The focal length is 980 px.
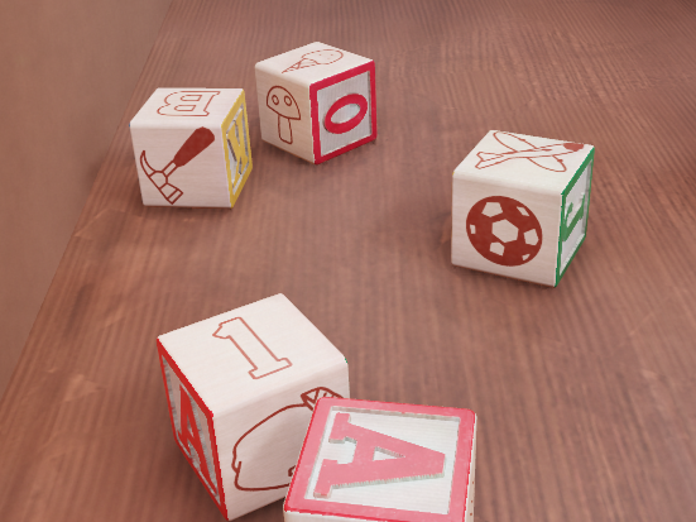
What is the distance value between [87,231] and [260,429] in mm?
137

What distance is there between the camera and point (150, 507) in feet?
0.662

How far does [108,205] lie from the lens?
12.48 inches

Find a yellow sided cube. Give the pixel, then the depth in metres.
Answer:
(210, 128), 0.294 metres

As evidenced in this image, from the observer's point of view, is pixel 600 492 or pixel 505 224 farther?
pixel 505 224

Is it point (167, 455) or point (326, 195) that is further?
point (326, 195)

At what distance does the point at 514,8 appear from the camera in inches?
18.34

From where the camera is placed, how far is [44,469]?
21.3cm

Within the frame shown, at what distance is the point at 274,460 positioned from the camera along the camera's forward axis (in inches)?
7.66

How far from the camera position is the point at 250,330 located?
7.96 inches

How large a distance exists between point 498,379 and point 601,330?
0.109 ft

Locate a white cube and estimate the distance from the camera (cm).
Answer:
[258,364], 19.2 cm

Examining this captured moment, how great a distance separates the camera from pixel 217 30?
46.2 centimetres

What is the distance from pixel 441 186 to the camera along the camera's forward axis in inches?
12.48

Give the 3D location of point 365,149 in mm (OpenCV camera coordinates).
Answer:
(6, -39, 343)

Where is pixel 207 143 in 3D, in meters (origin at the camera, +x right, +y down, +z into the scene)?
(-0.043, -0.036, 0.297)

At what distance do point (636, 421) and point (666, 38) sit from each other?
0.250 m

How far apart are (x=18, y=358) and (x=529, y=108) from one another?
21.0 centimetres

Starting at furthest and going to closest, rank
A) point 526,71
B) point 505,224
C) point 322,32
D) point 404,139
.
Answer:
point 322,32
point 526,71
point 404,139
point 505,224
